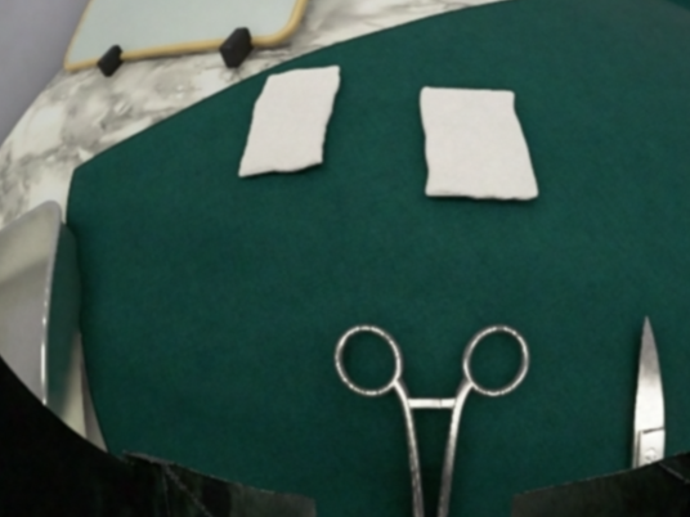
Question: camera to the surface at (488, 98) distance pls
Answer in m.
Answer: approximately 0.166 m

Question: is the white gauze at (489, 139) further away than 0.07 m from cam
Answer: yes

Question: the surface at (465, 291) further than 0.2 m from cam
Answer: no

